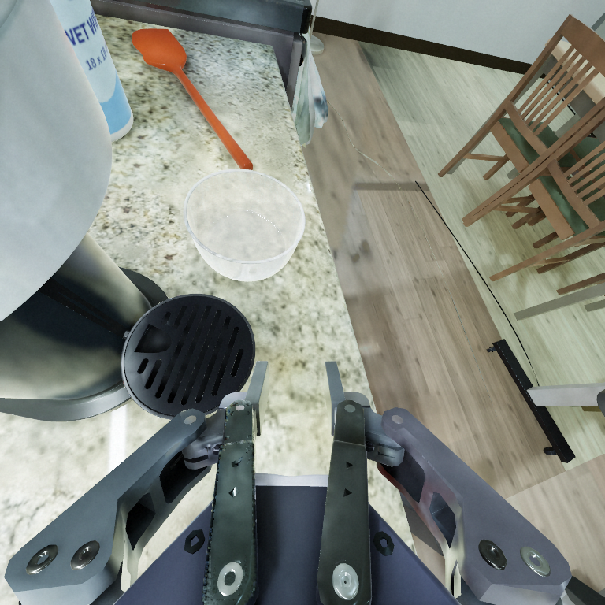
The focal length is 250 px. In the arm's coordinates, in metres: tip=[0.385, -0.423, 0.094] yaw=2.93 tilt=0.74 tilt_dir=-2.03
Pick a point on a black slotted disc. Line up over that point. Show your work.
Black slotted disc: pixel (179, 338)
Spot straight below the gripper: (276, 385)
Error right in the picture ~ -0.080 m
Error up in the picture ~ 0.026 m
Picture right, in the arm's axes = (cos(yaw), sin(yaw)) = (cos(2.93), sin(2.93)) = (-0.978, 0.210)
Picture up, in the arm's axes = (-sin(yaw), cos(yaw)) = (-0.210, -0.978)
Move = error right * picture right + error up * picture up = -0.080 * (-0.978, 0.210) + 0.026 * (-0.210, -0.978) = (0.073, -0.042) m
Target = tip + move = (0.385, -0.423) + (0.073, -0.042) = (0.458, -0.465) m
Length of the move = sqrt(0.073**2 + (-0.042)**2) = 0.084 m
Lined up before the move (within 0.02 m)? 0.084 >= 0.02, so no
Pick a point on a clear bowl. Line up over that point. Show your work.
Clear bowl: pixel (245, 223)
Spot straight below the gripper: (276, 385)
Error right in the picture ~ -0.047 m
Error up in the picture ~ 0.194 m
Picture right, in the arm's axes = (cos(yaw), sin(yaw)) = (cos(2.93), sin(2.93)) = (-0.978, 0.210)
Picture up, in the arm's axes = (-sin(yaw), cos(yaw)) = (-0.210, -0.978)
Move = error right * picture right + error up * picture up = -0.047 * (-0.978, 0.210) + 0.194 * (-0.210, -0.978) = (0.005, -0.200) m
Target = tip + move = (0.385, -0.423) + (0.005, -0.200) = (0.390, -0.623) m
Length of the move = sqrt(0.005**2 + (-0.200)**2) = 0.200 m
Lined up before the move (within 0.02 m)? 0.200 >= 0.02, so no
